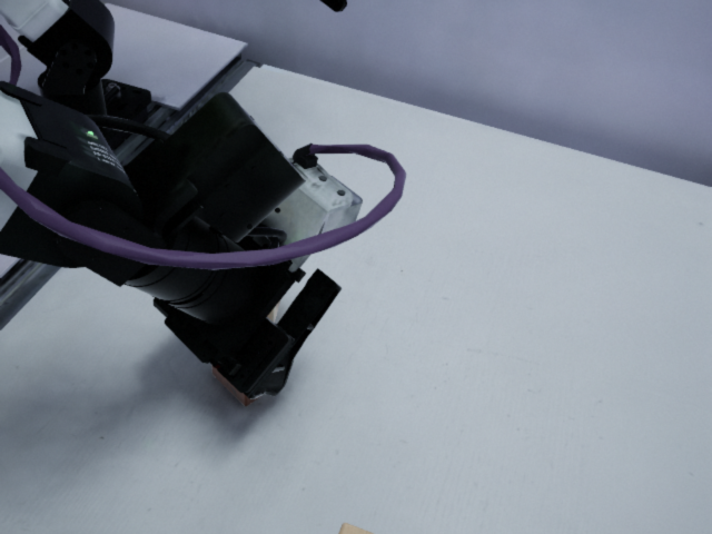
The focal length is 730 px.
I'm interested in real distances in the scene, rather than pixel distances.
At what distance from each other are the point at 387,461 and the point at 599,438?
0.603 ft

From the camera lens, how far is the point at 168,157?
40.6 cm

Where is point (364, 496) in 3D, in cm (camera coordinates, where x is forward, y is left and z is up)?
(55.1, -0.6, -17.4)

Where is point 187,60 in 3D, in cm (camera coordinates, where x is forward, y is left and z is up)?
(96.3, 22.4, 27.4)

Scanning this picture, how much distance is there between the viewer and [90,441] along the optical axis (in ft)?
1.832

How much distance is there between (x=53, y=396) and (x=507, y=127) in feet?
2.180

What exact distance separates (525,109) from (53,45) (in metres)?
0.573

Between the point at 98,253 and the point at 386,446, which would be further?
the point at 386,446

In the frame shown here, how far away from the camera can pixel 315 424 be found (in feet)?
1.939

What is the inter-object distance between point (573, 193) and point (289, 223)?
1.528ft

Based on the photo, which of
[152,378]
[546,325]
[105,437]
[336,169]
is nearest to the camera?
[105,437]

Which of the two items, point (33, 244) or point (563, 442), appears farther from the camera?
point (563, 442)

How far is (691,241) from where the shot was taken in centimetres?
81.4

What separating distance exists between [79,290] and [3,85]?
339 millimetres

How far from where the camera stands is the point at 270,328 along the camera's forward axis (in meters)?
0.508

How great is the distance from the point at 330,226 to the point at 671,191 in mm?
548

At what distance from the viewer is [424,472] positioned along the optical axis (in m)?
0.571

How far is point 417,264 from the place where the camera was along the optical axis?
0.739 m

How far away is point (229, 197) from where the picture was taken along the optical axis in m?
0.411

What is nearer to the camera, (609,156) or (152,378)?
(152,378)

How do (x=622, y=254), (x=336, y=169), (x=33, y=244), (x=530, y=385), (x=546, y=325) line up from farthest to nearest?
(x=336, y=169)
(x=622, y=254)
(x=546, y=325)
(x=530, y=385)
(x=33, y=244)

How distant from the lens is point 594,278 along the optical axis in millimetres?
753

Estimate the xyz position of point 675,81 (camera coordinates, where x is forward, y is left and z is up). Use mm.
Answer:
(864, -381, 221)
